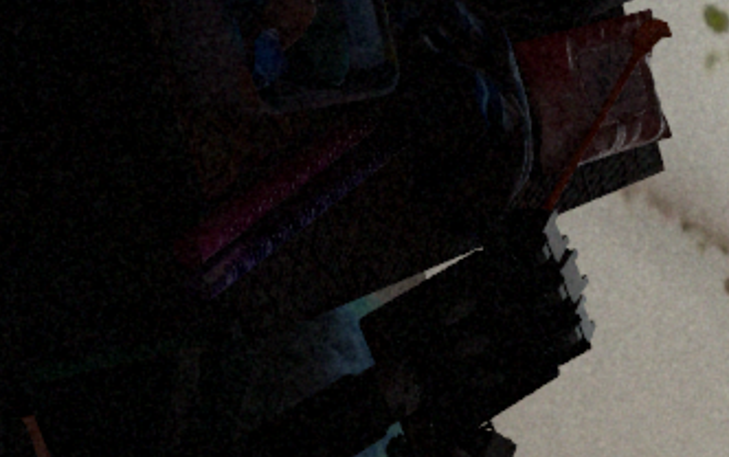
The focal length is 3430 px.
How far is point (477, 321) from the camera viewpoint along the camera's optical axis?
7.780 feet

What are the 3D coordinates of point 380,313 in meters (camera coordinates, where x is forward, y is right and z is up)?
(2.342, 0.011, -0.058)

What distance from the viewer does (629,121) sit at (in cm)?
277.4

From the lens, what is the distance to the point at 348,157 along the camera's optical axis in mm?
2502

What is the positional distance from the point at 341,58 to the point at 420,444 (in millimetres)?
280

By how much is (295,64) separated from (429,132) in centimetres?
18.8

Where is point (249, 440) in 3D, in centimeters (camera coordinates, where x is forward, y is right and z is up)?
(228.1, -7.7, -14.1)

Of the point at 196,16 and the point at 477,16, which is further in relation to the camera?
the point at 477,16

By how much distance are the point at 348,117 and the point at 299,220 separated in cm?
11.4

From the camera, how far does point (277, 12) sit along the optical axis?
234.0 cm

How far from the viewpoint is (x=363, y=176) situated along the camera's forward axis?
8.215ft

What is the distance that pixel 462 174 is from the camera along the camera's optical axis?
2.581 meters

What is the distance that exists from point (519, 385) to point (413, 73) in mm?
284

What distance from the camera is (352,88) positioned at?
2.493 meters

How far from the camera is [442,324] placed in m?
2.353

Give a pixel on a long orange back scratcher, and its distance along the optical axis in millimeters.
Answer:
(651, 29), 2741 millimeters
